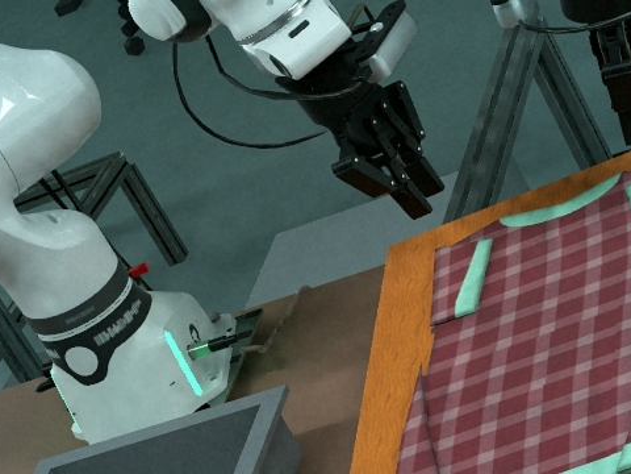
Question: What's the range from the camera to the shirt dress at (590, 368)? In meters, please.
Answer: 1.68

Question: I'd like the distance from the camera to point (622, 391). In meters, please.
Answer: 1.63

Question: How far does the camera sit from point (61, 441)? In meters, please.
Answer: 2.28

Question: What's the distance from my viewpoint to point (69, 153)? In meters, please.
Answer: 2.06

